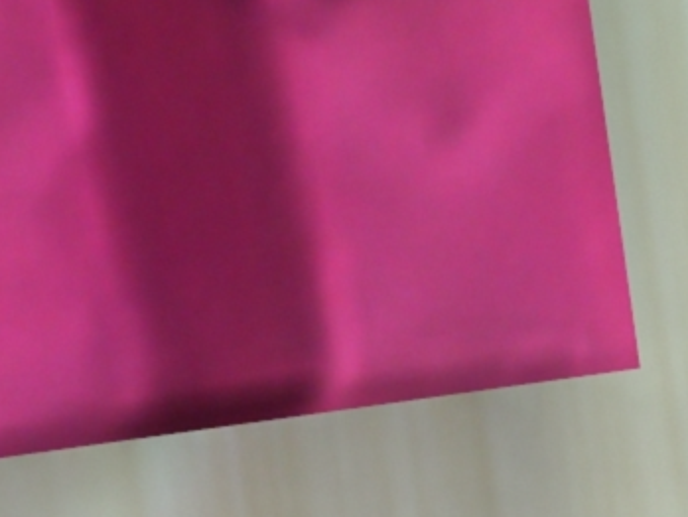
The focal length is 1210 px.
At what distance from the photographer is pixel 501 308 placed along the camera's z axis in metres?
0.151

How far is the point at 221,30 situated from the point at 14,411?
0.055 meters

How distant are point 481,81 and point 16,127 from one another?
58mm

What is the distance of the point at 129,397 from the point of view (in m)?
0.154

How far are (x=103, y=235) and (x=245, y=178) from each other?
0.063 feet

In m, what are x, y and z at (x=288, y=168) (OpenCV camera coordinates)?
(-0.007, -0.011, 0.150)

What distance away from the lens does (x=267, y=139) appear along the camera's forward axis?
149 mm

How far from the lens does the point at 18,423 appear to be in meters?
0.155

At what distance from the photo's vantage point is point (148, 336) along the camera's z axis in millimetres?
153

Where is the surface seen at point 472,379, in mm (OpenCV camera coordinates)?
(16, 15, 153)

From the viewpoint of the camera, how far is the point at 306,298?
152 millimetres

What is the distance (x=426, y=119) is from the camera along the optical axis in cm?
14.9

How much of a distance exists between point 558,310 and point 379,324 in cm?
2.2

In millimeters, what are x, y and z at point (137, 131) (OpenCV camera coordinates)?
(-26, -16, 150)

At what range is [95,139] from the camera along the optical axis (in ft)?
0.492

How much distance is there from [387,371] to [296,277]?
0.016 m

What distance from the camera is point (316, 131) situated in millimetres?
149

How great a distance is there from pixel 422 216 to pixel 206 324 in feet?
0.100
